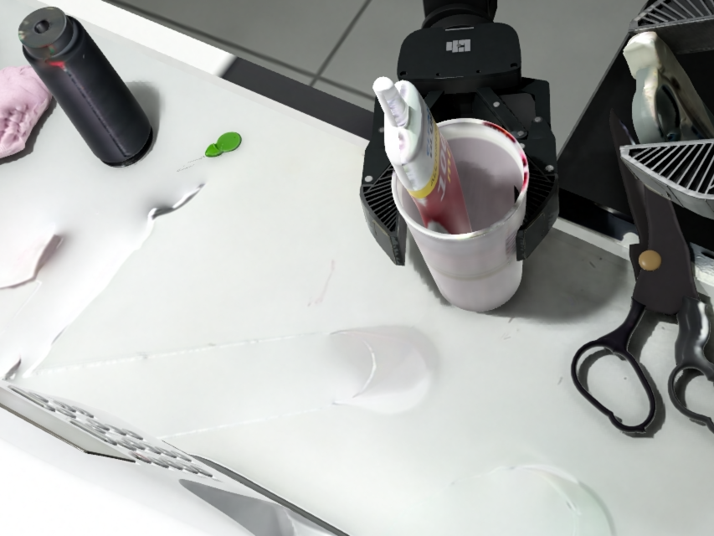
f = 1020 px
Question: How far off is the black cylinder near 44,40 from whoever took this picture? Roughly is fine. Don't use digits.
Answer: Sixty-two centimetres

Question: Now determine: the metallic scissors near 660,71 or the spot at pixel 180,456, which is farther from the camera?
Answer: The spot at pixel 180,456

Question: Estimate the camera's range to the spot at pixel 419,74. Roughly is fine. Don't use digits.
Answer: Sixty-two centimetres

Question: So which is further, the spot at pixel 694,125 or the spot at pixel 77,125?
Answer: The spot at pixel 77,125

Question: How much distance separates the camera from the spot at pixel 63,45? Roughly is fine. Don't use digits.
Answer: Sixty-two centimetres

